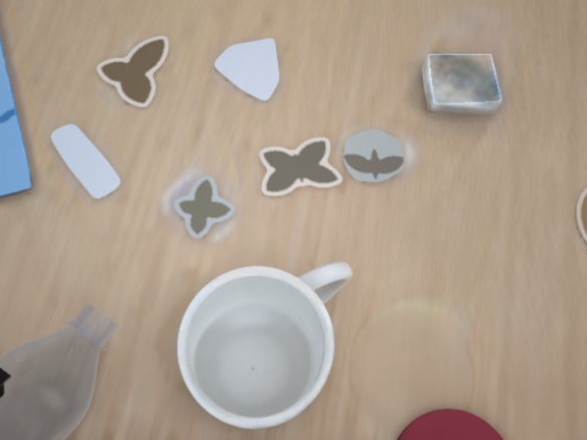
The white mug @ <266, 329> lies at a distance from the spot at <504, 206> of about 0.233m.
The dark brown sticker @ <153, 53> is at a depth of 0.548m.
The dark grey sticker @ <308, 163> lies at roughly 0.518m from the camera.
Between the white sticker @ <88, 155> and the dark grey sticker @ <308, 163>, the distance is 0.182m.
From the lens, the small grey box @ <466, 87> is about 0.542m away.
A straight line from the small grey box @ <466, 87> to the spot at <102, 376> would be 0.386m long.
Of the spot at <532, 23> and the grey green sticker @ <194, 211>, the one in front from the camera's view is the grey green sticker @ <194, 211>.
